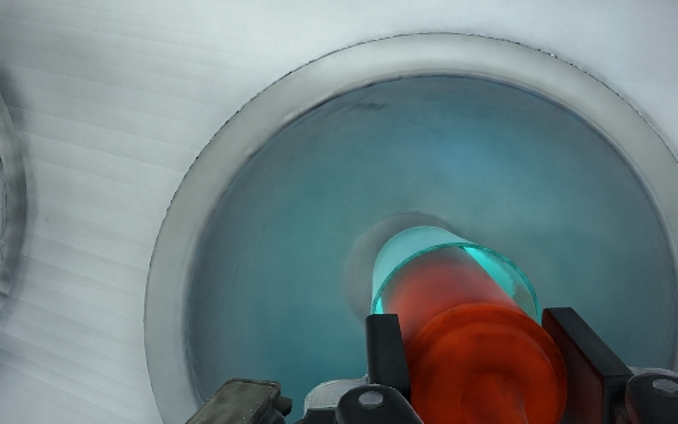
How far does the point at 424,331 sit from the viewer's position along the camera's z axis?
150 mm

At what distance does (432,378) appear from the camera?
0.471ft

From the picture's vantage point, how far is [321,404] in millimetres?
130

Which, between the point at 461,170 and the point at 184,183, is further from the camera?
the point at 461,170

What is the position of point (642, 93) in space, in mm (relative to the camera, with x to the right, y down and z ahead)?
(85, -33, 203)

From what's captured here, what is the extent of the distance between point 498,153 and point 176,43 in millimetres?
111

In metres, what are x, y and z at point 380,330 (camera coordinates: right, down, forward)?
(0.009, 0.025, 0.153)

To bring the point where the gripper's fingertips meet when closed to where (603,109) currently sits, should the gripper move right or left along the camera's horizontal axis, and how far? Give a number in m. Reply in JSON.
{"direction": "right", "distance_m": 0.043}

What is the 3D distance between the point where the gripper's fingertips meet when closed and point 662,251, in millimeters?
80

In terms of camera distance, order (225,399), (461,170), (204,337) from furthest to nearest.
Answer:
(461,170) > (204,337) > (225,399)

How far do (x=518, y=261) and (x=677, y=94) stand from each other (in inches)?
3.32

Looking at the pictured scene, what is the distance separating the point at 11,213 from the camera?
195mm

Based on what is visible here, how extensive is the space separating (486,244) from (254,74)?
11.4 centimetres

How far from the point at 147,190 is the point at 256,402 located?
4.21 inches

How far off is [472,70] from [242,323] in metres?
0.112

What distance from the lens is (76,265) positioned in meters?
0.206

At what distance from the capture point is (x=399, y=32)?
19.9cm

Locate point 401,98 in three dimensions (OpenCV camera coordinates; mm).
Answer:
(19, -35, 222)

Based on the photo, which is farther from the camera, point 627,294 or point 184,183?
point 627,294

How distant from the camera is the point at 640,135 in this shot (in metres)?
0.201

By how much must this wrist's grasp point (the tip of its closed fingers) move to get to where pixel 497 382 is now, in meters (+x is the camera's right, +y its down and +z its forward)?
(0.001, 0.001, -0.029)

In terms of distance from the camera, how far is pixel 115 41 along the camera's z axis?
0.650 feet

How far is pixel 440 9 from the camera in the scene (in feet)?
0.652

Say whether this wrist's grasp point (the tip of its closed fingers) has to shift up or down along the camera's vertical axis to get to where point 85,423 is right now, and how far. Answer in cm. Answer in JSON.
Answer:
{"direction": "down", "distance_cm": 3.0}

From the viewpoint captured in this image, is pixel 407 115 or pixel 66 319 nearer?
pixel 66 319

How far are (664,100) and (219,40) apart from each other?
125 mm

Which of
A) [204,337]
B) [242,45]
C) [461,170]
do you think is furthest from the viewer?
[461,170]
